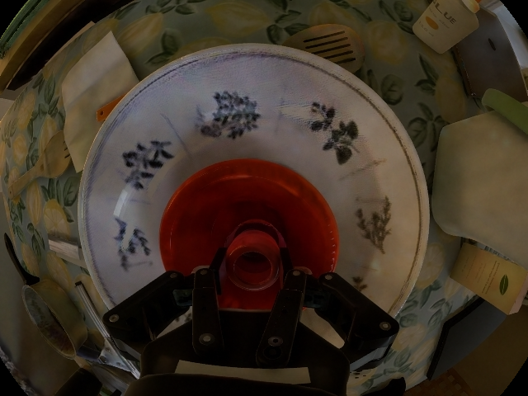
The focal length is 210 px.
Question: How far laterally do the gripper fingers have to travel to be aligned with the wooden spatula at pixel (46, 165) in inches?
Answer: left: 12.9 inches

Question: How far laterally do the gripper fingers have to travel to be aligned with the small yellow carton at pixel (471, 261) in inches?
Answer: right: 12.7 inches

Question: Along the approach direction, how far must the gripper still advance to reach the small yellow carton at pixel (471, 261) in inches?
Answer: 0.9 inches

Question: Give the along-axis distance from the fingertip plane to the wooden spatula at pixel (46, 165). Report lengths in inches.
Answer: 2.1 inches

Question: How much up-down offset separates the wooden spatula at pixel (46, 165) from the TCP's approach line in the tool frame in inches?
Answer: up: 3.5 inches

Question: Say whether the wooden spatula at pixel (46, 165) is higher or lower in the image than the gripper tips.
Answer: higher

